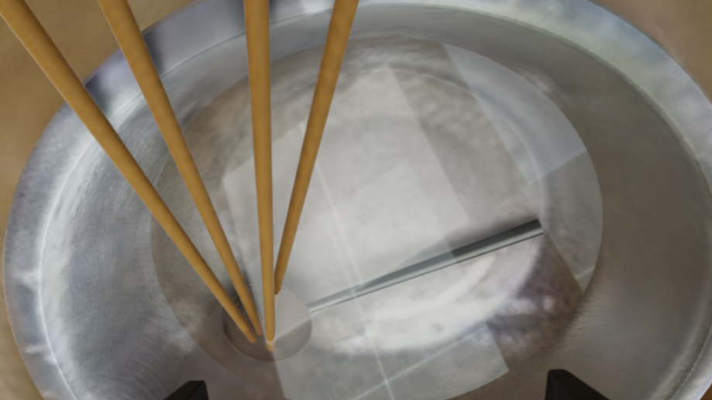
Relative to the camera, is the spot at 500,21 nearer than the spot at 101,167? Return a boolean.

true

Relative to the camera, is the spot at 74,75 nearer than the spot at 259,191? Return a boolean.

true

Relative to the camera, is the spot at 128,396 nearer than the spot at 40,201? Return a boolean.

false

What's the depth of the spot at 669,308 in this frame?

roughly 25.1 centimetres

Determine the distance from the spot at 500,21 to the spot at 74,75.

roughly 11.9 centimetres

